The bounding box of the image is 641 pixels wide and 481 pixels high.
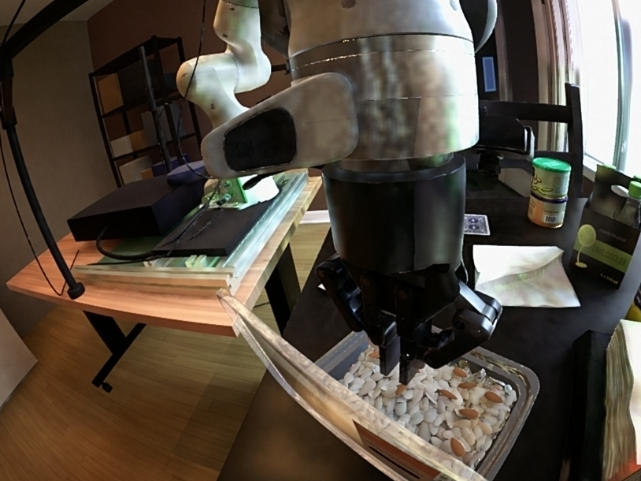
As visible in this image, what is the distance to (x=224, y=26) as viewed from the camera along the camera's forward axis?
494 millimetres

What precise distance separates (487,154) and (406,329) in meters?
0.123

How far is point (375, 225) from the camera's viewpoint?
5.08 inches

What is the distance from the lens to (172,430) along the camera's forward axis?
3.092 feet

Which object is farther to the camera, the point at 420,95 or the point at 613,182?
the point at 613,182

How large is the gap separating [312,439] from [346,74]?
29.8 centimetres

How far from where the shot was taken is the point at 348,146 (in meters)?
0.107

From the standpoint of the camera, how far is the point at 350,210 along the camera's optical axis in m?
0.134

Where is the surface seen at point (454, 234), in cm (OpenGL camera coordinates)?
(6.4, 0.3, -13.5)

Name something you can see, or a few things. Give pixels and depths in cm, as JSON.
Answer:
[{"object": "canister", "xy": [551, 188], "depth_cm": 45.6}, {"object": "white paper", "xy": [512, 277], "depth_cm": 37.2}]

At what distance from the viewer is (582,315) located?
294mm

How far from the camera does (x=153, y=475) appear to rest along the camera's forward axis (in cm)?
75.7

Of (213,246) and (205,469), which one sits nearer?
(213,246)

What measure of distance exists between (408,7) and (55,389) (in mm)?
2051

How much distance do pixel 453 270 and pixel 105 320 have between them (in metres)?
1.565

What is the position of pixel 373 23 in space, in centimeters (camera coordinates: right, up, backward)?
(1.8, 7.4, -8.3)

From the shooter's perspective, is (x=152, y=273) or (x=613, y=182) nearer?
(x=613, y=182)

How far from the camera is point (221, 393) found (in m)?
1.109
